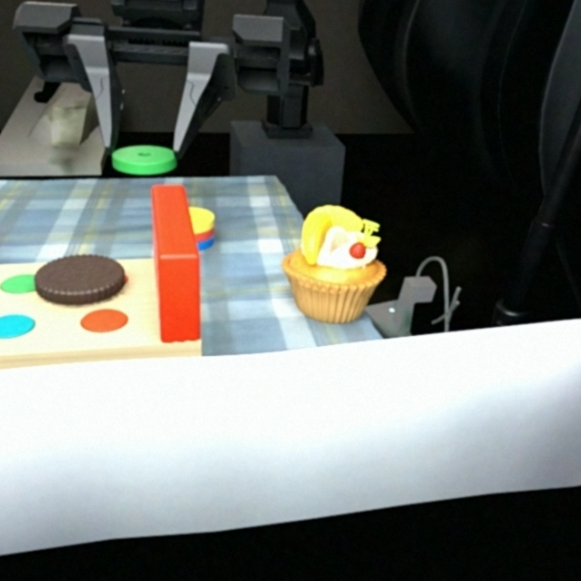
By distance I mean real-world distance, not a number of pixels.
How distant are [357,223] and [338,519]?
270 mm

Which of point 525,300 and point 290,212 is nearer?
point 525,300

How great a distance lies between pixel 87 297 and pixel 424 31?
0.929 meters

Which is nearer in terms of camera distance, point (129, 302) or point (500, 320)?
point (129, 302)

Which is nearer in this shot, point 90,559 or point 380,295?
point 90,559

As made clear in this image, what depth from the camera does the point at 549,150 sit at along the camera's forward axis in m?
0.713

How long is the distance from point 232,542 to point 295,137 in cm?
74.8

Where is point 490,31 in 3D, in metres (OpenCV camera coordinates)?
(0.284, -0.369, 0.930)

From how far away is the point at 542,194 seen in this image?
3.221 ft

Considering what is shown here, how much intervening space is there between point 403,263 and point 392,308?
0.425m

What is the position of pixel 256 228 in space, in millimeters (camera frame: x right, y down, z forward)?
(-31, -57, 604)

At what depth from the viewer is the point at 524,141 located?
915 millimetres

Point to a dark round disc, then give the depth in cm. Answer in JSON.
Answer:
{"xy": [87, 280], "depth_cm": 33.6}

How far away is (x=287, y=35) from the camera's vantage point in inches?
17.45

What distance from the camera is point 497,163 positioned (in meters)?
1.102

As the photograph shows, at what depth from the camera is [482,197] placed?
1.441 metres

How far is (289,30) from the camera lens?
0.446 meters

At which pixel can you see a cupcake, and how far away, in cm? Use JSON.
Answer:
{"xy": [341, 279], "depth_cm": 43.4}

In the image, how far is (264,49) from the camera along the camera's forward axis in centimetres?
46.6
